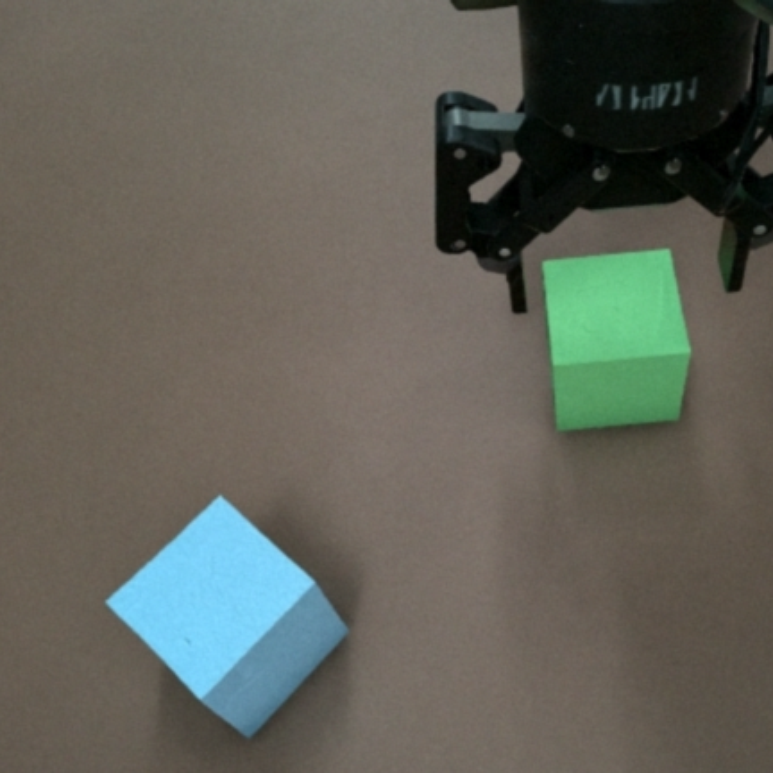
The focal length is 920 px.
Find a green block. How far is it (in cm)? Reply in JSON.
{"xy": [614, 364], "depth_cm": 40.9}
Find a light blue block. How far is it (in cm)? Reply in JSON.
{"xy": [244, 620], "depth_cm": 35.4}
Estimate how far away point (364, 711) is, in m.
0.39
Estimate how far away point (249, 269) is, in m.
0.53
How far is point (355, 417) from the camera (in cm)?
47.1
